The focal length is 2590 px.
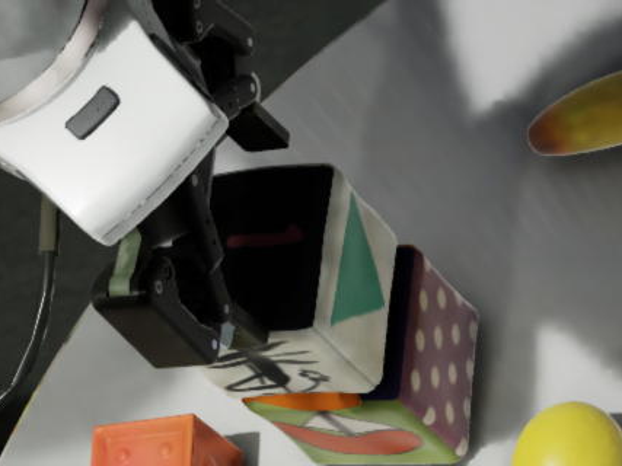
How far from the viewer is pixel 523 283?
1.222 meters

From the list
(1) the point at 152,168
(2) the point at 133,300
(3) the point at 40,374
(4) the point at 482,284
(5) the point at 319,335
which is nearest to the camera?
(1) the point at 152,168

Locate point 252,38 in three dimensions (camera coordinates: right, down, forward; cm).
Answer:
(-2.4, -8.1, 108.2)

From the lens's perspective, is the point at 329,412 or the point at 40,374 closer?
the point at 329,412

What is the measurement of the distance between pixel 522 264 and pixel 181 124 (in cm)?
36.5

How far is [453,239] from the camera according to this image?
1.247m

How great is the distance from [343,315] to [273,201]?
0.057 metres

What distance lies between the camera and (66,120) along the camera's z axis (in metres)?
0.906

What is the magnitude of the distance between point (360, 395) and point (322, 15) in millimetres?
1161

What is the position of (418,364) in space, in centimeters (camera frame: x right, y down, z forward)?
(4.8, 5.8, 114.7)

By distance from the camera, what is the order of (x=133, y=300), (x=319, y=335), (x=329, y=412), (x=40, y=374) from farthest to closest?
(x=40, y=374) → (x=329, y=412) → (x=319, y=335) → (x=133, y=300)

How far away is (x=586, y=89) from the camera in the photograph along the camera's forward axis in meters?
1.211

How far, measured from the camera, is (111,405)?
129.0cm

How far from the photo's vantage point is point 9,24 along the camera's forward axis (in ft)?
2.888

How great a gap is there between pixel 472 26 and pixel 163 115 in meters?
0.423

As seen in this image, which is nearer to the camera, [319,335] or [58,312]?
[319,335]

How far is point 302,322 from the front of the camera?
1072mm

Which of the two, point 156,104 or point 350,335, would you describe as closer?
point 156,104

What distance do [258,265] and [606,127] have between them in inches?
8.06

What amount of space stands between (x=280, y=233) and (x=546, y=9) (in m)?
0.252

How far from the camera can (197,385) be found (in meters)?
1.274

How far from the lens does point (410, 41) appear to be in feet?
4.285

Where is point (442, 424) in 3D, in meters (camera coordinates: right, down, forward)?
(0.059, 0.086, 1.165)
